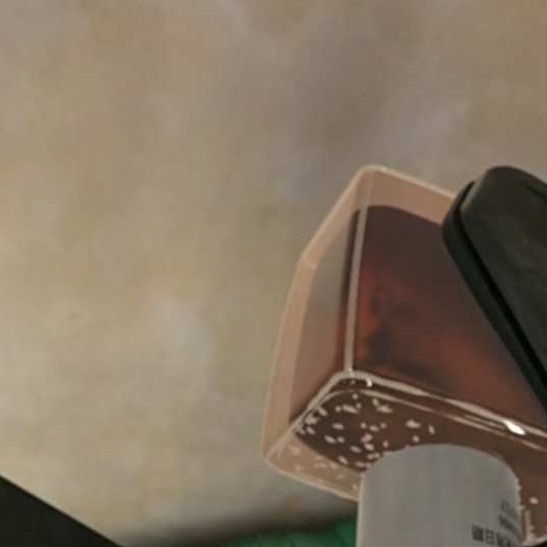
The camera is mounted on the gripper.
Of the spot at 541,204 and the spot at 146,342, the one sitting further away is the spot at 146,342.
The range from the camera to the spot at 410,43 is 7.6 inches.
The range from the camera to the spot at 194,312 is 7.7 inches.
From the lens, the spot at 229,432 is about 8.0 inches away.
